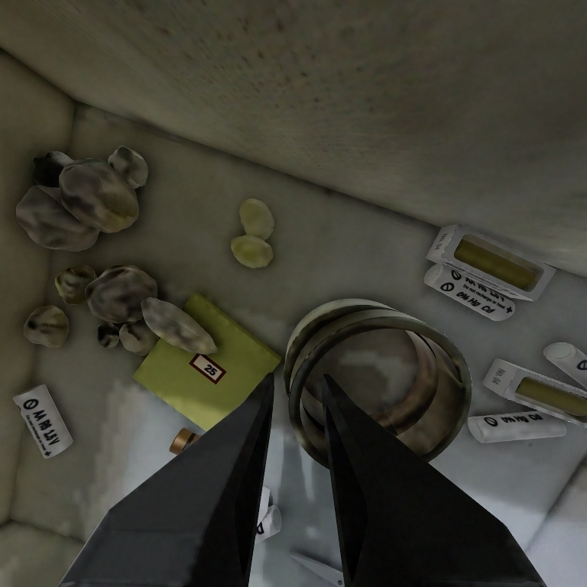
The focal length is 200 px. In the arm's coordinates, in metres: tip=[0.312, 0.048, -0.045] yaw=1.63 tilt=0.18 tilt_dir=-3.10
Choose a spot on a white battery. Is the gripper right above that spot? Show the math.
White battery: pixel (453, 281)
Spot straight below the gripper: (298, 375)
Gap right in the picture ≈ 0.086 m
Gap up in the picture ≈ 0.055 m
Picture right, in the arm's axes = (cos(yaw), sin(yaw)) = (cos(1.63), sin(1.63)) = (-0.059, 0.998)
Picture up, in the arm's axes = (-sin(yaw), cos(yaw)) = (-0.998, -0.059)
Move = gap right × picture right + gap up × picture up = 0.086 × (-0.059, 0.998) + 0.055 × (-0.998, -0.059) = (-0.060, 0.083) m
New position = tip + move = (0.312, 0.048) + (-0.060, 0.083) = (0.252, 0.131) m
Distance to move = √((-0.060)² + 0.083²) = 0.102 m
Lined up (within 0.02 m)? 0.102 ≥ 0.02, so no
